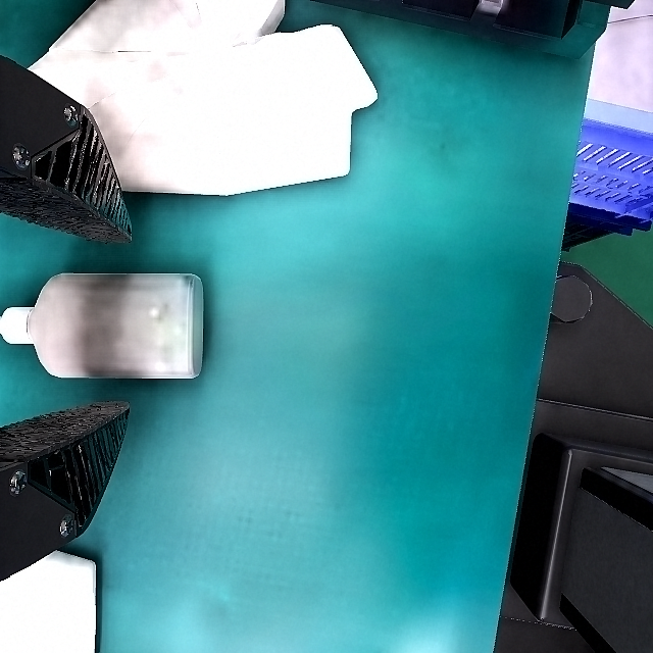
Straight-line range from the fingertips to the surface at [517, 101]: 16.3 cm.
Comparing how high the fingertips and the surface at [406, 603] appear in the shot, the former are higher.
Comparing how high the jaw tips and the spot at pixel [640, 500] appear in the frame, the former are higher.
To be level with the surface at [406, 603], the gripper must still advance 1.6 cm.
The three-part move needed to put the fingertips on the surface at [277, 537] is 5.3 cm right, 7.8 cm down and 1.2 cm forward.
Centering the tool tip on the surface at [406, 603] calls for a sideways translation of 9.9 cm right.
